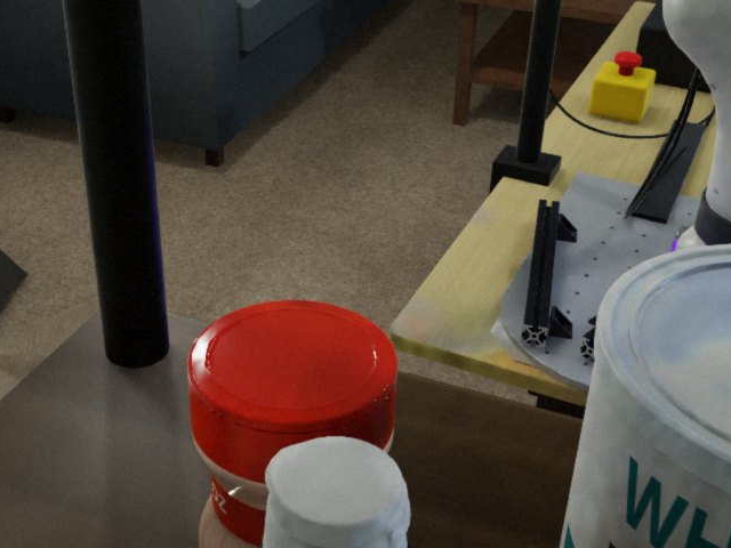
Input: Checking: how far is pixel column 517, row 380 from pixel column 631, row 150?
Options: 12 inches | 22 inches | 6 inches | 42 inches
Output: 22 inches
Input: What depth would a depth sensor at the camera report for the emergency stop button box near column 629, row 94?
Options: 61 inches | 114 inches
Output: 61 inches
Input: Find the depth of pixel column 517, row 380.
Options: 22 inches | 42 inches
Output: 42 inches
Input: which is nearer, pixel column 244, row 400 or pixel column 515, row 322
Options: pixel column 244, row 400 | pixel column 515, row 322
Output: pixel column 244, row 400
